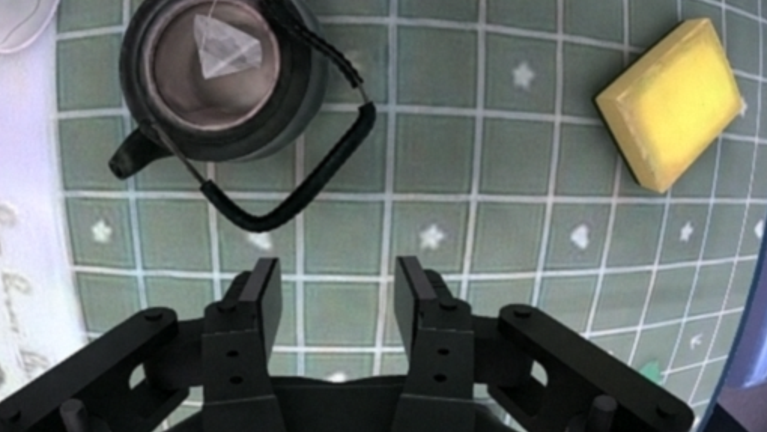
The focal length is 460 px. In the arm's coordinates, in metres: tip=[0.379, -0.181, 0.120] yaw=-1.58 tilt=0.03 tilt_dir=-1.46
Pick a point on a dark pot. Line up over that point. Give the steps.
Dark pot: pixel (208, 122)
Going straight down, the gripper lands at: (332, 213)
Error right in the image ≈ -0.054 m
Error up in the image ≈ 0.055 m
Image right, in the arm's axes = (cos(yaw), sin(yaw)) = (cos(-1.58), sin(-1.58)) = (-0.009, -1.000)
Image up, in the arm's axes = (-sin(yaw), cos(yaw)) = (1.000, -0.009)
Move = error right × image right + error up × image up = -0.054 × (-0.009, -1.000) + 0.055 × (1.000, -0.009) = (0.055, 0.054) m
Goal = tip + move = (0.379, -0.181) + (0.055, 0.054) = (0.434, -0.127) m
Distance to move = √(0.055² + 0.054²) = 0.077 m
Lined up before the move (within 0.02 m)? 0.077 ≥ 0.02, so no
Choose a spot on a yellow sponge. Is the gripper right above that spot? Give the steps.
Yellow sponge: pixel (662, 89)
Going straight down, the gripper lands at: (332, 213)
Error right in the image ≈ 0.189 m
Error up in the image ≈ 0.075 m
Image right, in the arm's axes = (cos(yaw), sin(yaw)) = (cos(-1.58), sin(-1.58)) = (-0.009, -1.000)
Image up, in the arm's axes = (-sin(yaw), cos(yaw)) = (1.000, -0.009)
Move = error right × image right + error up × image up = 0.189 × (-0.009, -1.000) + 0.075 × (1.000, -0.009) = (0.073, -0.190) m
Goal = tip + move = (0.379, -0.181) + (0.073, -0.190) = (0.452, -0.371) m
Distance to move = √(0.073² + (-0.190)²) = 0.204 m
Lined up (within 0.02 m)? 0.204 ≥ 0.02, so no
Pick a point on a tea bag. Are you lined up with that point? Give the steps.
Tea bag: pixel (241, 45)
Going straight down, the gripper lands at: (332, 213)
Error right in the image ≈ -0.038 m
Error up in the image ≈ 0.087 m
Image right, in the arm's axes = (cos(yaw), sin(yaw)) = (cos(-1.58), sin(-1.58)) = (-0.009, -1.000)
Image up, in the arm's axes = (-sin(yaw), cos(yaw)) = (1.000, -0.009)
Move = error right × image right + error up × image up = -0.038 × (-0.009, -1.000) + 0.087 × (1.000, -0.009) = (0.087, 0.037) m
Goal = tip + move = (0.379, -0.181) + (0.087, 0.037) = (0.466, -0.144) m
Distance to move = √(0.087² + 0.037²) = 0.095 m
Lined up (within 0.02 m)? 0.095 ≥ 0.02, so no
